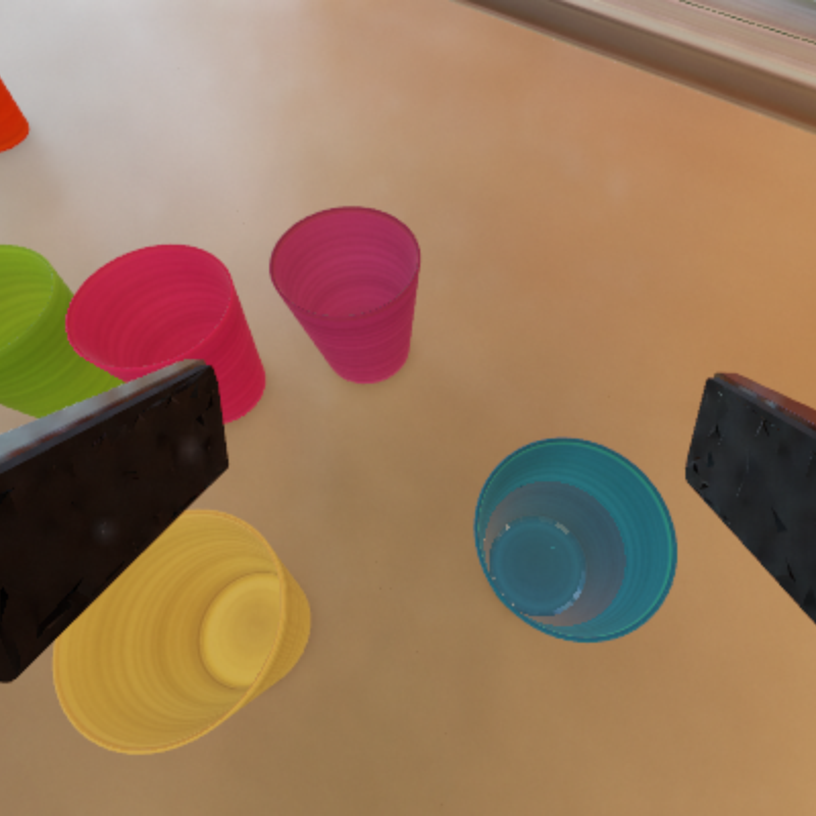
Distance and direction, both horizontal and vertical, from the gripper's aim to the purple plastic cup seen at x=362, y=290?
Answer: left 63 millimetres, up 2 millimetres
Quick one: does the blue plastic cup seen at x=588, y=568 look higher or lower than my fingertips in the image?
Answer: lower
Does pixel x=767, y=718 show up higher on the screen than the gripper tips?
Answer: no
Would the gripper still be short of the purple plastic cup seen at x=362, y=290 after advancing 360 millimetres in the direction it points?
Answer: no
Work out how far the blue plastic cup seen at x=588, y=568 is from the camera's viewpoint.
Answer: ~205 millimetres
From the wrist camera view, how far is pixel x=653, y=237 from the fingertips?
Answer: ~336 millimetres
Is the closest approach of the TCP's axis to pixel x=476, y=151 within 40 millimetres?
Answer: no
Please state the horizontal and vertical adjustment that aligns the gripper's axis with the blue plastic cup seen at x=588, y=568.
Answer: right 57 millimetres, down 101 millimetres
